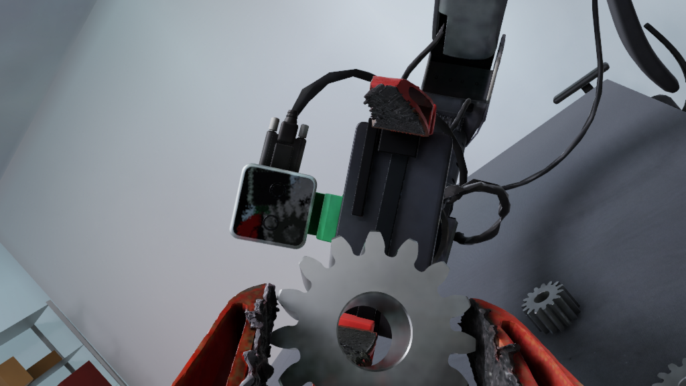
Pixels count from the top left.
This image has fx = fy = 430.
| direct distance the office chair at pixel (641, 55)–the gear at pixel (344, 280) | 62in |
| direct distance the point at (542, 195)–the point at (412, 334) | 26in |
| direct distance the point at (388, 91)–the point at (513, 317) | 3in |
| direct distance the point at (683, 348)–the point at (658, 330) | 1in |
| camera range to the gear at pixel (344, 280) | 4in |
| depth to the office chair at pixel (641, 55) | 51in |
